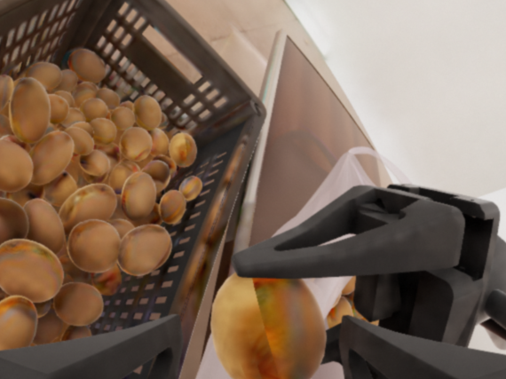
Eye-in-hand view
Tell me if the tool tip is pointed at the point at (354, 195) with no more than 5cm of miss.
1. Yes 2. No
2.
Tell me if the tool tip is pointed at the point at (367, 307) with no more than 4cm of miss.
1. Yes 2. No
2.
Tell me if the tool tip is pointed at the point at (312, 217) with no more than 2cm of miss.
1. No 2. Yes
1.
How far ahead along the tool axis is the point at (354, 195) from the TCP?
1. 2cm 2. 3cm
2.
